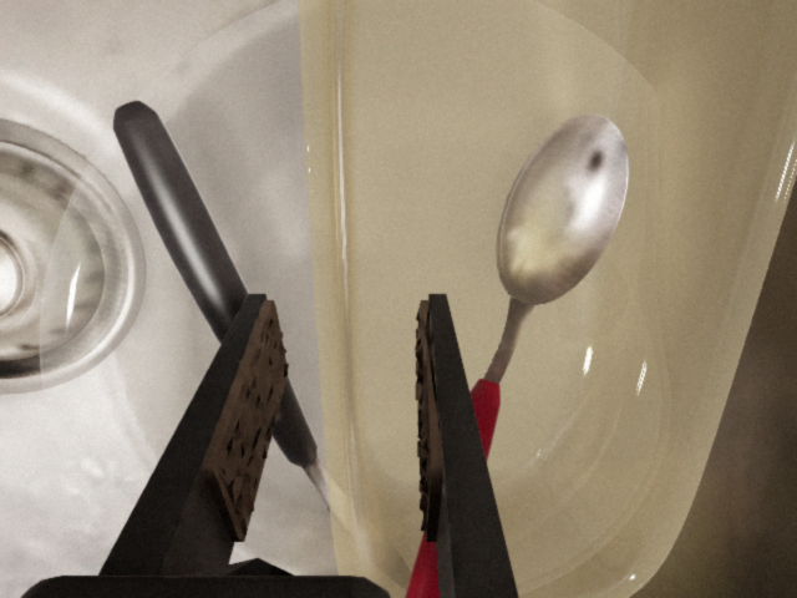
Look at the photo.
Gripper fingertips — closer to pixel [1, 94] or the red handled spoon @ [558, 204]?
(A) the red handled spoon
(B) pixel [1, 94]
A
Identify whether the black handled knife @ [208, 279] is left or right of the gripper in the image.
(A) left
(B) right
A
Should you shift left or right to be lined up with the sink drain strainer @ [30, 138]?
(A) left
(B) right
A
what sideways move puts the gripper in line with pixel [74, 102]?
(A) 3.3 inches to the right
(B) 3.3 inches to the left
B
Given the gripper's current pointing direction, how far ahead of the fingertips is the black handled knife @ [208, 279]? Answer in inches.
0.6 inches
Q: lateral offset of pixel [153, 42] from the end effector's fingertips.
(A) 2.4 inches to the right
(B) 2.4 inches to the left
B
